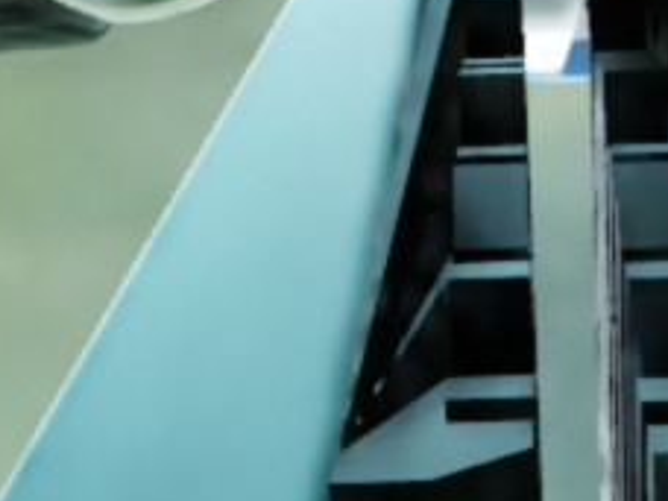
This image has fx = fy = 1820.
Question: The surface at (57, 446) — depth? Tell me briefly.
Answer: Somewhere near 3.8 cm.

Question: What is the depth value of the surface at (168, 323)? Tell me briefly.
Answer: About 4.3 cm.

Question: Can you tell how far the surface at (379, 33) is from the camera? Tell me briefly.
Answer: Maybe 6.0 cm.

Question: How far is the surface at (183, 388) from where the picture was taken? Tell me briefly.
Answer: Approximately 4.0 cm.

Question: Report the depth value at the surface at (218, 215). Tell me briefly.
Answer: It's about 4.8 cm away.

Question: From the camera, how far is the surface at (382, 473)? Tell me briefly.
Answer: Around 3.6 cm.

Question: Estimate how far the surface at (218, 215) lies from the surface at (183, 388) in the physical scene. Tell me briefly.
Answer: I'd say 0.9 cm.

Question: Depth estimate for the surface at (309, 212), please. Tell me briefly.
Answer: 4.8 cm, roughly.

